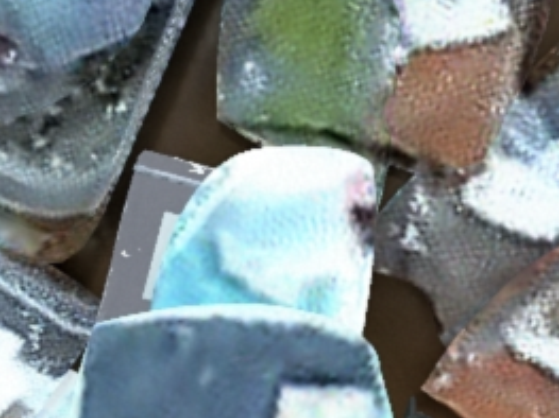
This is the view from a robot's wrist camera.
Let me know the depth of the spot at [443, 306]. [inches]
The depth is 5.9 inches.
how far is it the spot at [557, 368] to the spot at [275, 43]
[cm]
Around 12.4 centimeters.
